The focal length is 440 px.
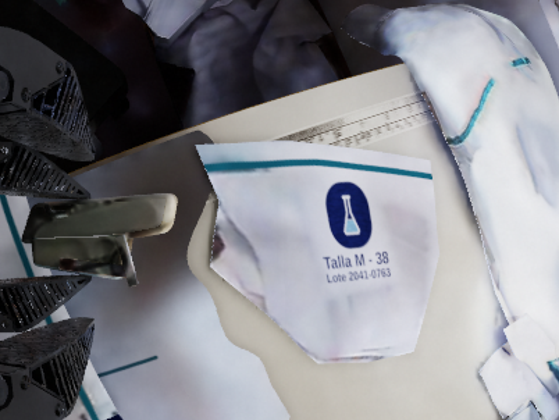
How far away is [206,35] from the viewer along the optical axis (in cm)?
65.4

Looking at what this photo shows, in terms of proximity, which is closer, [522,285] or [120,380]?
[120,380]

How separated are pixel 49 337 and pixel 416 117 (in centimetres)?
33.2

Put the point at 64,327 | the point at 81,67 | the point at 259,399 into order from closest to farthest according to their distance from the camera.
the point at 64,327, the point at 259,399, the point at 81,67

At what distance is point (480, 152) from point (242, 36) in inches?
17.01

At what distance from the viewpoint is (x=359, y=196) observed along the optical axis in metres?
0.347

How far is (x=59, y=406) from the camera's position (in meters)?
0.125

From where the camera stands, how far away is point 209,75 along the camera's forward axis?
2.125 feet

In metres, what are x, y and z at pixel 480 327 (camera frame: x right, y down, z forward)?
(0.192, 0.110, 0.375)

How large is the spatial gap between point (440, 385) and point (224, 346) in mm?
205

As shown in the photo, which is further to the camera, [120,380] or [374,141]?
[374,141]

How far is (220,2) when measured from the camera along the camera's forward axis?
66.5 centimetres

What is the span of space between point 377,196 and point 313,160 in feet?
0.201

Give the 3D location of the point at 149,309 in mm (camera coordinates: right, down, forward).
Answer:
(-94, 72, 302)

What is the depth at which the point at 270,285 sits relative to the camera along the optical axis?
1.068 ft

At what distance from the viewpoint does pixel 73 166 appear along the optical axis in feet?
2.759

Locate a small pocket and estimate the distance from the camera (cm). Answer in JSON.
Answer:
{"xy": [323, 277], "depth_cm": 33.6}

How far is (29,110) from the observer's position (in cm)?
11.7
